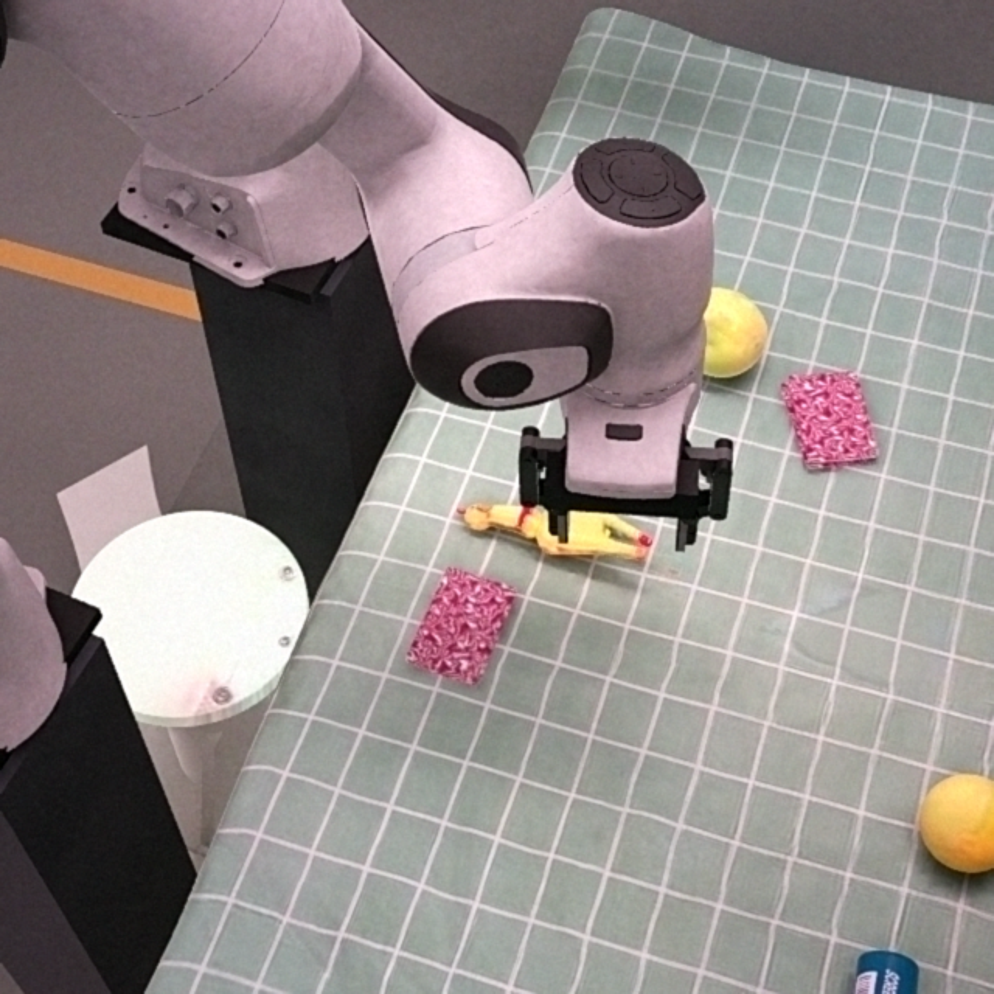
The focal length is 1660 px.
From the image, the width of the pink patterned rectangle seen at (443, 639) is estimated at 0.056 m.
